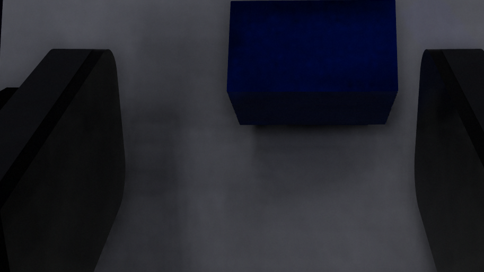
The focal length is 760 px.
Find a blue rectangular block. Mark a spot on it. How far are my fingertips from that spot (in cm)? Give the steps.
Where the fingertips would meet: at (267, 137), depth ~ 9.4 cm
Blue rectangular block: at (348, 41), depth ~ 9.4 cm
Ahead = object depth - fingertip depth = 9.4 - 9.4 = 0.0 cm
Right of the fingertips ~ 1.0 cm
Down from the fingertips ~ -1.2 cm
Distance = sqrt(ahead**2 + right**2 + down**2) = sqrt(0.0**2 + 1.0**2 + (-1.2)**2) = 1.6 cm
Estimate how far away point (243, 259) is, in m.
0.110
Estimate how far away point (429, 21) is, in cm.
12.3
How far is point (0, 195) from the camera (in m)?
0.062
